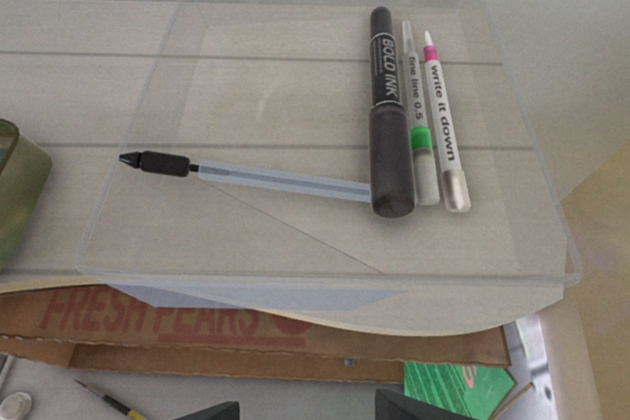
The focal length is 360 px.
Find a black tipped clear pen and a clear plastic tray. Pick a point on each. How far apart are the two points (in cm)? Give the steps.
Black tipped clear pen: at (179, 169), depth ~ 14.1 cm
Clear plastic tray: at (133, 216), depth ~ 15.1 cm
Difference across the image ~ 3.0 cm
Depth difference = 15.1 - 14.1 = 1.0 cm
Distance = sqrt(difference across the image**2 + depth difference**2) = sqrt(3.0**2 + 1.0**2) = 3.2 cm
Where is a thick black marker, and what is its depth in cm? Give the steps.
Location: (393, 125)
Edge pixels: (369, 113), (407, 111)
Size in pixels = sqrt((407 - 369)**2 + (113 - 111)**2) = 38 px
Real size ~ 1.8 cm
Depth = focal length * real size / size in pixels = 360 * 1.8 / 38 = 17.1 cm
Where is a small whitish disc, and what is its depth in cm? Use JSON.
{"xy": [20, 408], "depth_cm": 26.1}
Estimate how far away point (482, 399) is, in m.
0.180
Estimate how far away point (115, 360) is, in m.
0.280
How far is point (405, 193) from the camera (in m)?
0.142
